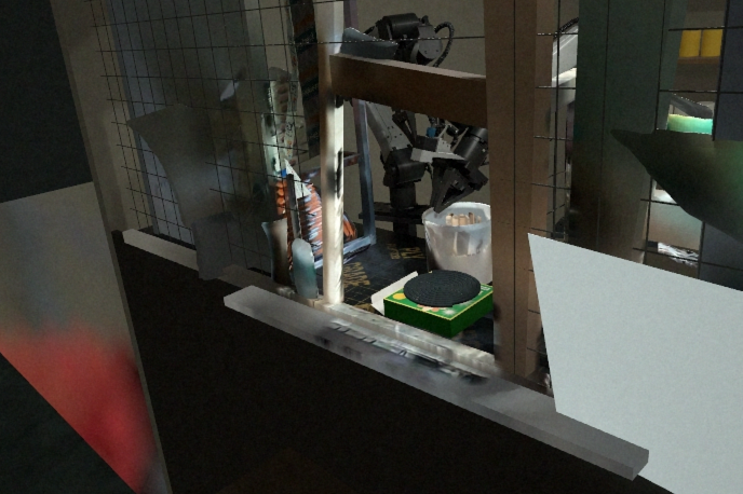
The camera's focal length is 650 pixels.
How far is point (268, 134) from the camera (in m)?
1.148
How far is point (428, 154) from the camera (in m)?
1.150
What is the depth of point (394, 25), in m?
1.347
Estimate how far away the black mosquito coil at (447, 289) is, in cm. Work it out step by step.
Actual size ~ 12.7 cm
Endpoints: (403, 289), (480, 289)
Size in pixels = 480 - 403 = 77 px
Distance from the camera = focal length * actual size / size in pixels = 650 * 12.7 / 77 = 107.2 cm
